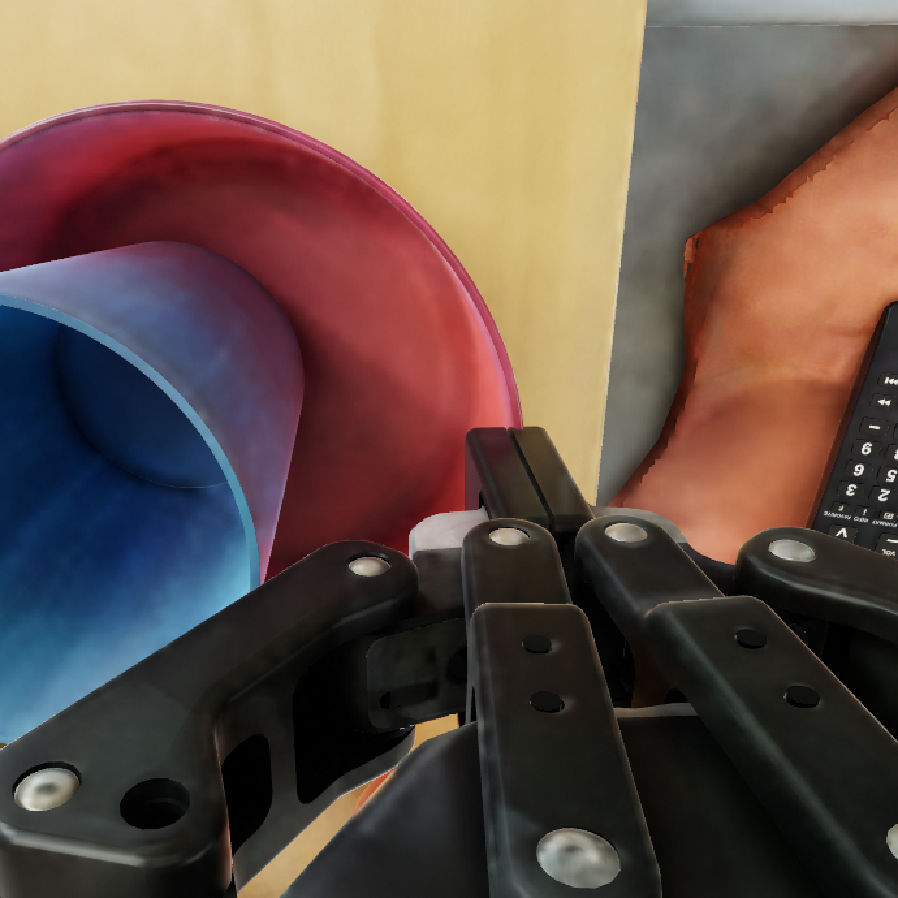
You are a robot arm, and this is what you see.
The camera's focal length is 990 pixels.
gripper move toward the blue cup at x=29, y=558 (cm)	8.9 to the left / 2.5 down / 1.8 forward
L/R of the black remote control at x=889, y=491 w.r.t. gripper	right
the black remote control at x=889, y=491 above/below tool axis (wrist cam) (cm)	12.6 down
TCP to the black remote control at x=889, y=491 along tool axis (cm)	25.5
